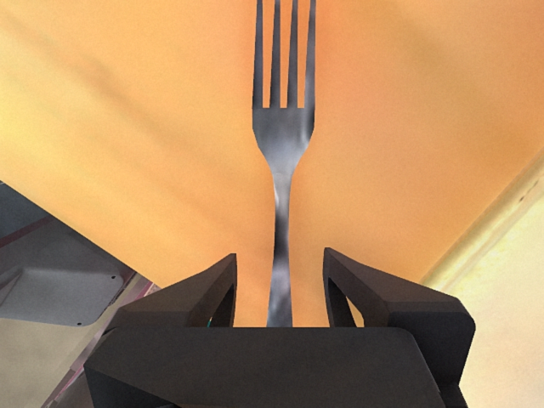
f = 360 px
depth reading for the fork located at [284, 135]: 151 mm
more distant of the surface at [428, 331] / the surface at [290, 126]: The surface at [290, 126]
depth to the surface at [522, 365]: 178 mm
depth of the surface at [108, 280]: 949 mm
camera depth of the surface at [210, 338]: 77 mm
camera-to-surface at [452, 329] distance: 81 mm
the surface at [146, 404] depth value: 71 mm
